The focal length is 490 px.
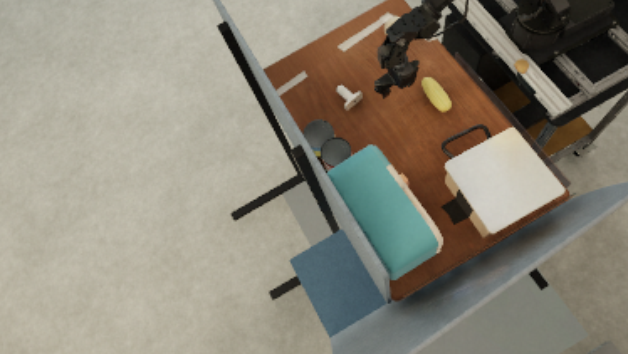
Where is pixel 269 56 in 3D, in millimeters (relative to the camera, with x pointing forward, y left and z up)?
(1948, 181, 487)

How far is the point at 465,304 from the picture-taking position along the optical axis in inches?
31.96

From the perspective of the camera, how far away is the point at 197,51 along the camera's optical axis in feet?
6.594

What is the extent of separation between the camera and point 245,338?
160.9 cm

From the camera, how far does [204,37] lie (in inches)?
79.83

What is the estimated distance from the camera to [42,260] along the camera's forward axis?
180.3 centimetres

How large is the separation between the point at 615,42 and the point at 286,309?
117.0cm

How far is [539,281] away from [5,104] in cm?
216.9

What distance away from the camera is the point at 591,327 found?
1.475 meters

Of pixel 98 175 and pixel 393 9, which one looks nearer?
pixel 393 9

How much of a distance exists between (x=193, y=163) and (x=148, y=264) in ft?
1.289

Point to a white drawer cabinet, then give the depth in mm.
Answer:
(499, 198), 874 mm

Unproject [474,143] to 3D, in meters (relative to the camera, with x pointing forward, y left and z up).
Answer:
(1.017, -0.327, 0.070)

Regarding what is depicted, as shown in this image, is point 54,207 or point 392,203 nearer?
point 392,203

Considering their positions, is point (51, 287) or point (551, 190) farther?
point (51, 287)

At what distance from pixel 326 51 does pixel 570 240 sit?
2.118 feet

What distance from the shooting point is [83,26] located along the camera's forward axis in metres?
2.151

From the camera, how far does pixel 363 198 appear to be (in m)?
0.859
